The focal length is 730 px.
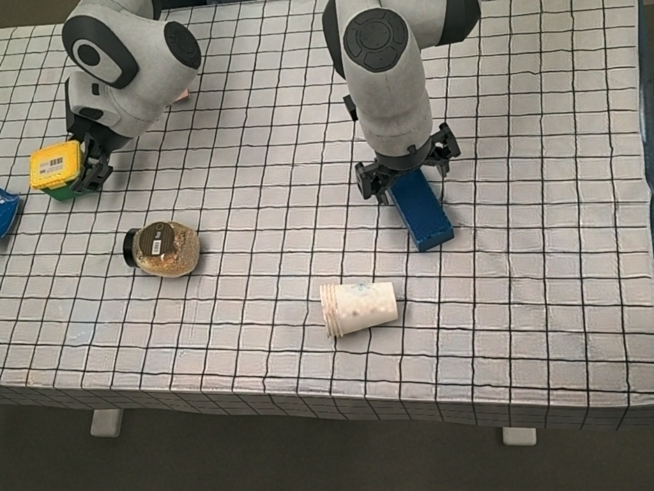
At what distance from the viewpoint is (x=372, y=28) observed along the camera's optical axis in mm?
763

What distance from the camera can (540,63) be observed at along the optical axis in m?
1.13

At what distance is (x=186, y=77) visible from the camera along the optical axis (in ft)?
3.30

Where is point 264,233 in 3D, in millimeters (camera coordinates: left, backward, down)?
(96, -1115, -18)

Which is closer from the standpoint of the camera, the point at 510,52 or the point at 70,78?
the point at 70,78

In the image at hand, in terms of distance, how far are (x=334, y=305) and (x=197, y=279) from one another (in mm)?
252

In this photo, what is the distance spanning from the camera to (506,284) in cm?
99.8

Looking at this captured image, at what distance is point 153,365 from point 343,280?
30.4 cm

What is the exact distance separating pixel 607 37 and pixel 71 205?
900 millimetres

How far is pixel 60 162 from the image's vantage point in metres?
1.17

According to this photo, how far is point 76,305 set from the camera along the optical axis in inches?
44.79

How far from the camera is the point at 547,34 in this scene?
45.22 inches

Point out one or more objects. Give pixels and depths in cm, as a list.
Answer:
- dark blue box (414, 190): 104.8 cm
- white paper cups (349, 302): 96.8 cm
- clear jar (149, 243): 106.6 cm

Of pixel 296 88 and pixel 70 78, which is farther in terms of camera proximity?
pixel 296 88

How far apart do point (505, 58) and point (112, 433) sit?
1283 millimetres

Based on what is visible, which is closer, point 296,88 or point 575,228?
point 575,228

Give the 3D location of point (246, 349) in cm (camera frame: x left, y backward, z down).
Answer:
(11.5, -104.4, 14.8)

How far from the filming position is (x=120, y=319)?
1.11 meters
